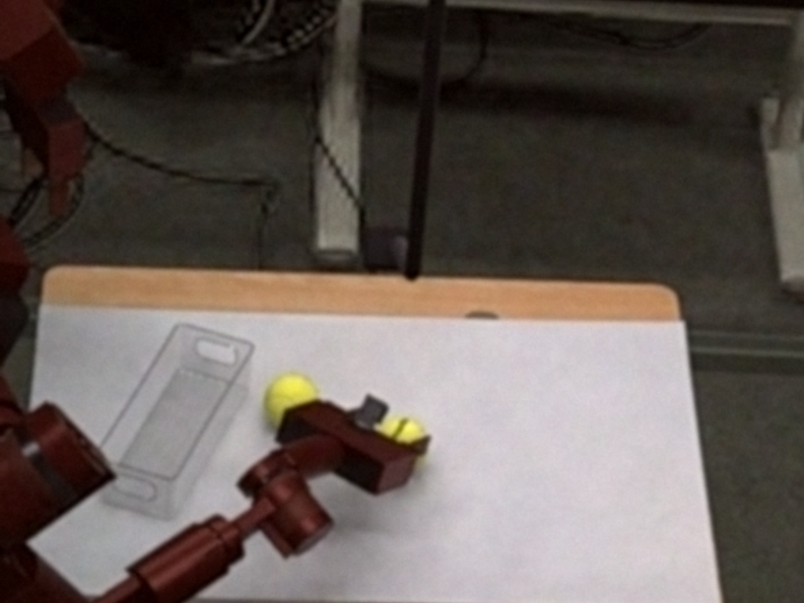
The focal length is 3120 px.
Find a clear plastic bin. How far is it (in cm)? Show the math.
Location: (153, 452)
Edge pixels: (132, 396), (216, 445)
Apparent size = sqrt((216 - 132)**2 + (445 - 396)**2) = 97 px
Actual size ~ 11.6 cm
Distance from the camera = focal length * actual size / apparent size = 3120 * 11.6 / 97 = 373.1 cm
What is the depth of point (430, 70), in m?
2.652
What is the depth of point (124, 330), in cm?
379.4
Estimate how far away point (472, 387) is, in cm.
377.8
